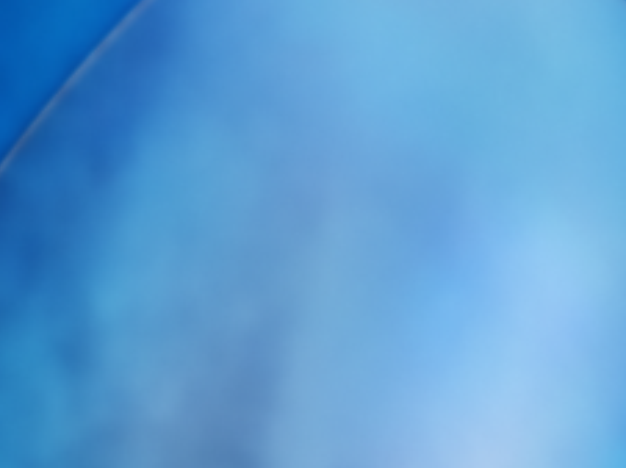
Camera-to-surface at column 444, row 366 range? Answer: 169 mm.
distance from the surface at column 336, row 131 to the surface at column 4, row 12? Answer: 100 mm.
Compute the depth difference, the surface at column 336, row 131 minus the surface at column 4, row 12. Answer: 62 mm.
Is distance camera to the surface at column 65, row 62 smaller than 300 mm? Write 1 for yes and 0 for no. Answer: 1
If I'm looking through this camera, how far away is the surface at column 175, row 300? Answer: 160 mm.
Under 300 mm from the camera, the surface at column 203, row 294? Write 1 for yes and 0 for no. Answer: 1
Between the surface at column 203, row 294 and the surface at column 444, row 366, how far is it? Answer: 81 mm.
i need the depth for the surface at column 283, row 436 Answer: 164 mm.
